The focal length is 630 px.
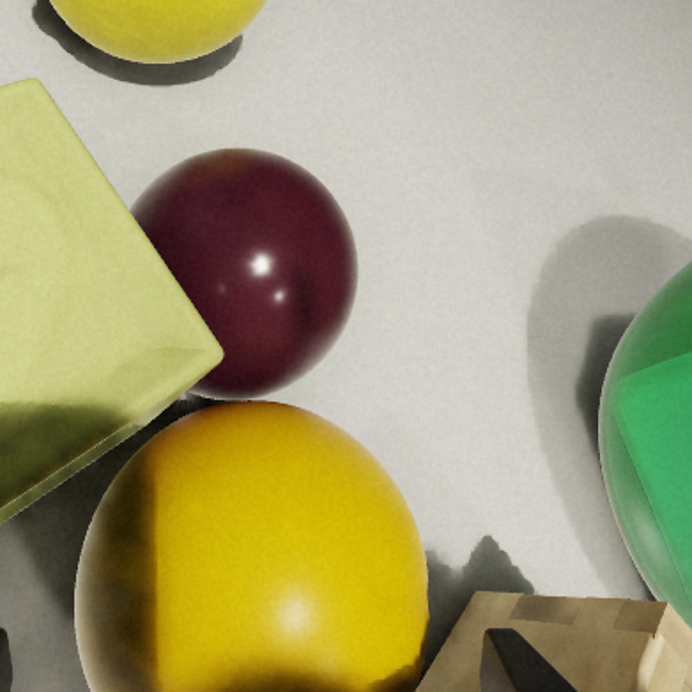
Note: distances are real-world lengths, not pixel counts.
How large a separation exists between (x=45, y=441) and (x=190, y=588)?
27 millimetres

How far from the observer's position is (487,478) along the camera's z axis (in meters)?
0.182

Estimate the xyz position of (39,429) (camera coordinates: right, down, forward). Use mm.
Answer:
(-40, 11, 81)

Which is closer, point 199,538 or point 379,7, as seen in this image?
point 199,538

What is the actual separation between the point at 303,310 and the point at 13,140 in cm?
5.6

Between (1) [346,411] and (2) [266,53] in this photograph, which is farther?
(2) [266,53]

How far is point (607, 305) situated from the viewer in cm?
23.2

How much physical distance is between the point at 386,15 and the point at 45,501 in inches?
7.80

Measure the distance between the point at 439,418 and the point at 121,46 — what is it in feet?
0.419

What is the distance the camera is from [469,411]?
0.186 metres

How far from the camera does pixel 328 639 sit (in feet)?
0.284

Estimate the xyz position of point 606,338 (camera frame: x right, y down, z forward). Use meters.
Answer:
(0.088, -0.004, 0.226)

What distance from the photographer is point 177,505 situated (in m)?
0.092

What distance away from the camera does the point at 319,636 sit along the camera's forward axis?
8.6 centimetres

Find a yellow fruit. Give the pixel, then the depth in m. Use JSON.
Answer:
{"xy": [266, 556], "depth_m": 0.087}

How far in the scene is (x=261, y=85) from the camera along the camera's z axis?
7.26 inches

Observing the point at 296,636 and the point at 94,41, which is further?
the point at 94,41

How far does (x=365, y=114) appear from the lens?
20.3cm
